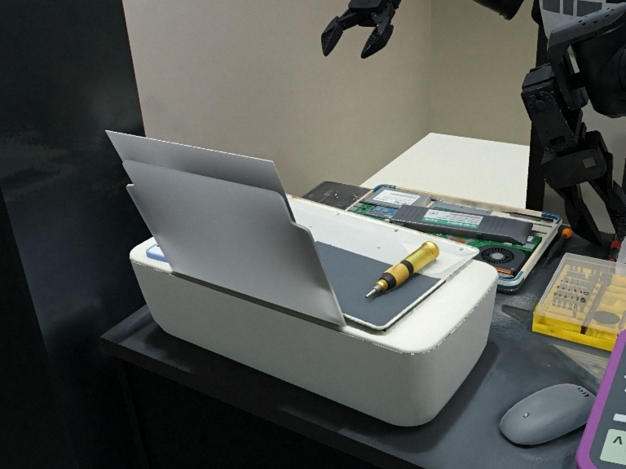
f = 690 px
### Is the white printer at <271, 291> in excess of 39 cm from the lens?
yes

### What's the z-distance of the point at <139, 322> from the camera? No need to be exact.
Roughly 96 cm.

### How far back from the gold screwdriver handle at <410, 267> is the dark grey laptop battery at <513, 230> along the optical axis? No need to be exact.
27 cm, approximately.

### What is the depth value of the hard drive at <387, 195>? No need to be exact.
Close to 122 cm.

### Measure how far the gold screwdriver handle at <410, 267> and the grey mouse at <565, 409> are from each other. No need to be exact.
Close to 22 cm.

